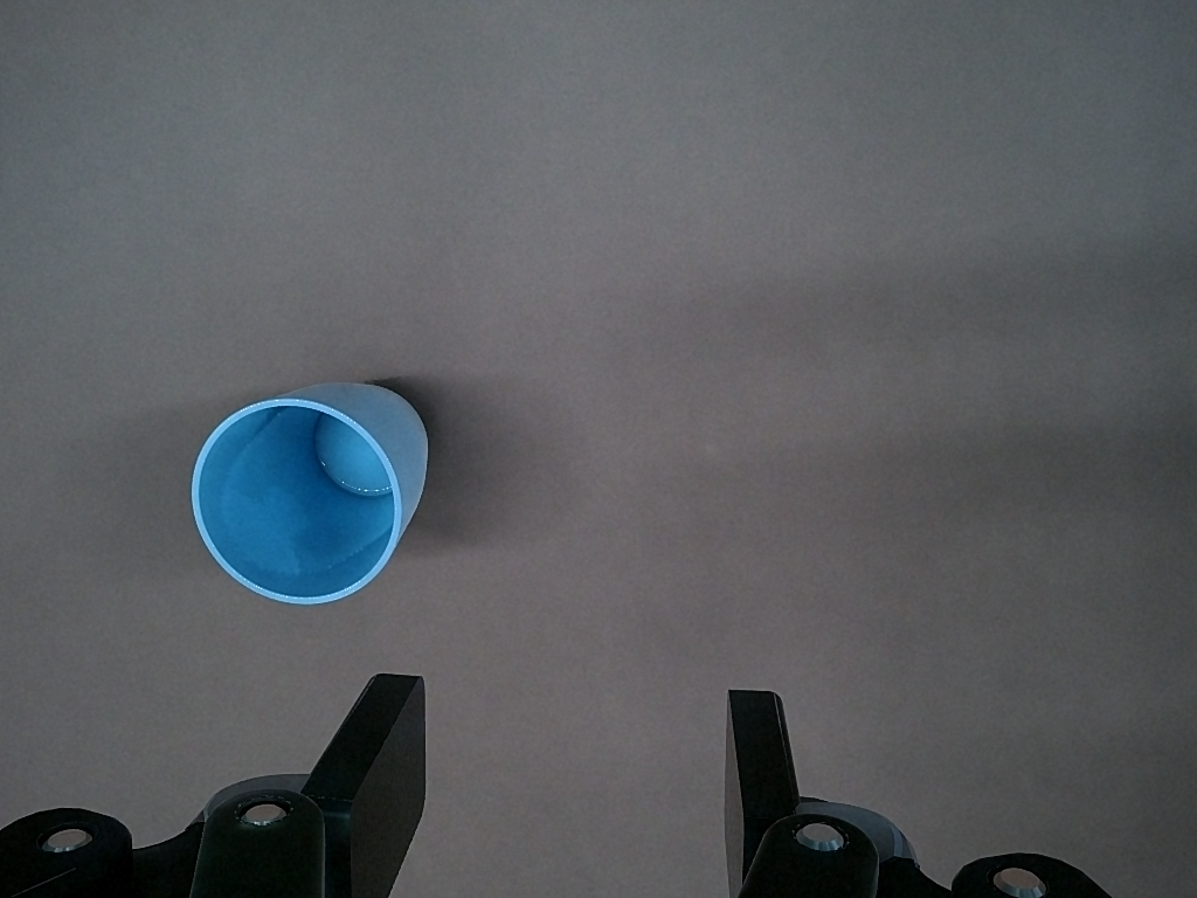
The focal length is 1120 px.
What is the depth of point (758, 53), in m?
0.469
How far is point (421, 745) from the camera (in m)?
0.161
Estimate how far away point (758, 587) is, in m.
0.520
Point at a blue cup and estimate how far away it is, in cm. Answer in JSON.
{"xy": [291, 527], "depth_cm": 47.1}
